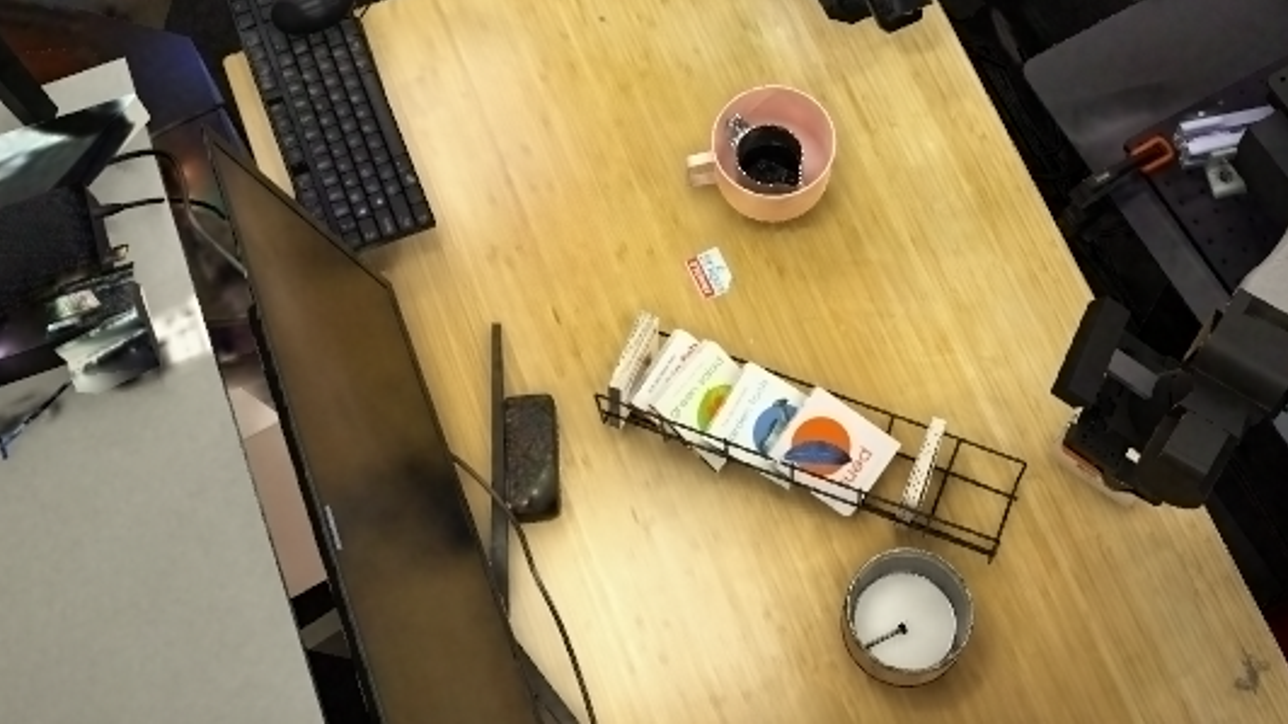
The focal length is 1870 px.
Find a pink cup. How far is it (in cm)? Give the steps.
Location: (812, 129)
Opposite edges: (736, 210), (798, 91)
Apparent size = √((798 - 736)² + (210 - 91)²) = 134 px
Actual size ≈ 13.8 cm
Distance = focal length · actual size / apparent size = 1870 · 13.8 / 134 = 192.6 cm
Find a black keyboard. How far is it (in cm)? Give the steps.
Location: (337, 71)
Opposite edges: (261, 102), (372, 58)
Apparent size = √((372 - 261)² + (102 - 58)²) = 119 px
Actual size ≈ 12.7 cm
Distance = focal length · actual size / apparent size = 1870 · 12.7 / 119 = 199.6 cm
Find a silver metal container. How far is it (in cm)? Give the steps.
Location: (892, 575)
Opposite edges: (875, 679), (936, 557)
Apparent size = √((936 - 875)² + (679 - 557)²) = 136 px
Actual size ≈ 13.0 cm
Distance = focal length · actual size / apparent size = 1870 · 13.0 / 136 = 178.8 cm
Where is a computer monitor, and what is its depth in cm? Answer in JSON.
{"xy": [434, 560], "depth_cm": 159.6}
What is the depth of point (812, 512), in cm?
182.7
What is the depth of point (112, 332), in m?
1.83
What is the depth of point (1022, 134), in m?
2.73
